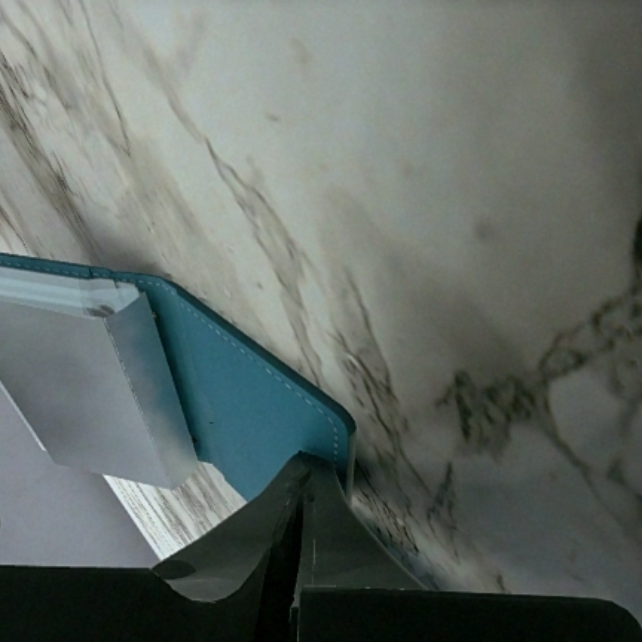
Ignoring sideways offset, point (128, 42) is ahead of the fingertips along the gripper's axis by 3.9 cm.
In the gripper's forward direction, the gap from the tips to the blue card holder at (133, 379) measures 3.1 cm.
To line the gripper up with the blue card holder, it needs to move 6.0 cm to the left.
In the gripper's forward direction, the gap from the tips to point (280, 36) measures 0.7 cm.
